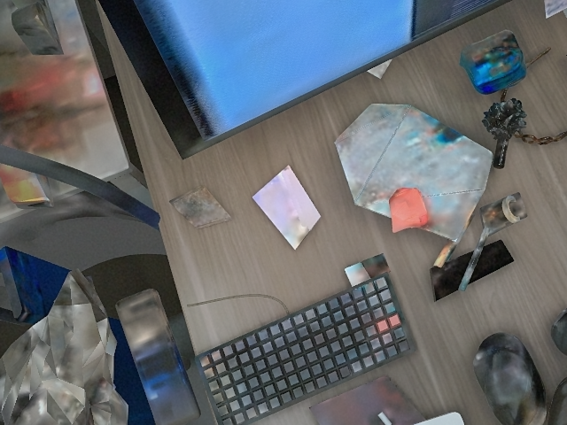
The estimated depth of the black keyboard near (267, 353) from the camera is 96.4 cm.
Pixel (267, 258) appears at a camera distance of 101.5 cm.
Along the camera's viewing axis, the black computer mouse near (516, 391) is 88.2 cm out.
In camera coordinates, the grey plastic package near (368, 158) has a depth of 99.1 cm.
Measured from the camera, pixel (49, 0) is 120.7 cm away.
